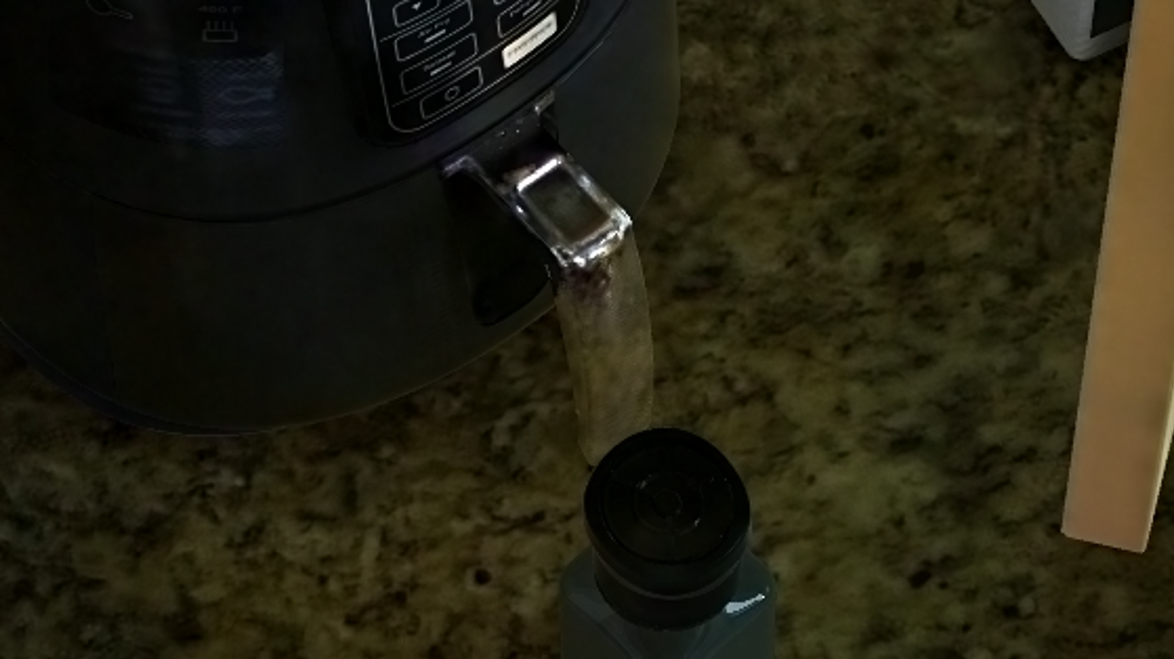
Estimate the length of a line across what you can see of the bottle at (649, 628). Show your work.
Real span ~ 7.1 cm
Endpoints: (561, 628), (774, 628)
Span in pixels = 774 - 561 = 213 px
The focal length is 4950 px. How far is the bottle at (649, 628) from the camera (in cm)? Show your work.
Depth = focal length * real span / span in pixels = 4950 * 7.1 / 213 = 165.0 cm
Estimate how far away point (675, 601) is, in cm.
157.9
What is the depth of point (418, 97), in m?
1.60
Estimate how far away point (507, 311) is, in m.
1.78
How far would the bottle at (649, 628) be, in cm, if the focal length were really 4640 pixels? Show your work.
Depth = focal length * real span / span in pixels = 4640 * 7.1 / 213 = 154.7 cm
